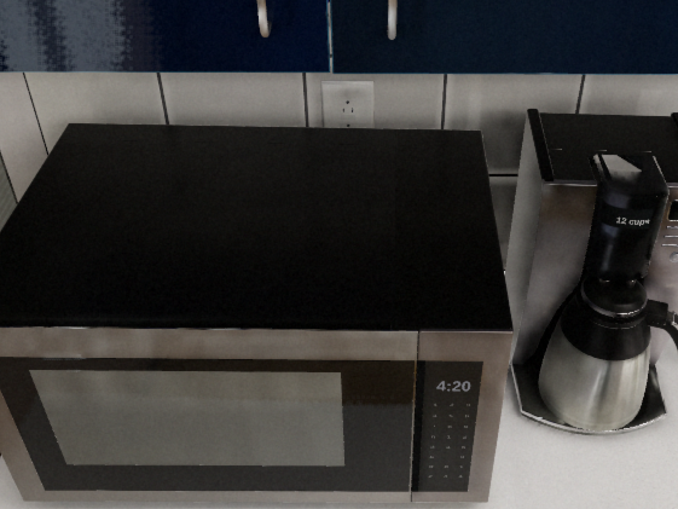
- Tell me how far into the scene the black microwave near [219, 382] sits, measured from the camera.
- 85.8cm
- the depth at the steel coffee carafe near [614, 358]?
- 99.2cm
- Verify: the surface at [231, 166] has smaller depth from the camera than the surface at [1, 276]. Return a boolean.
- false
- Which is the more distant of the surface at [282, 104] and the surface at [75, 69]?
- the surface at [282, 104]
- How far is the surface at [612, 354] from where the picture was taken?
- 99.0cm
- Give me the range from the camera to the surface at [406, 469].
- 94.5cm
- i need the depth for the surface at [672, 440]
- 106.8cm
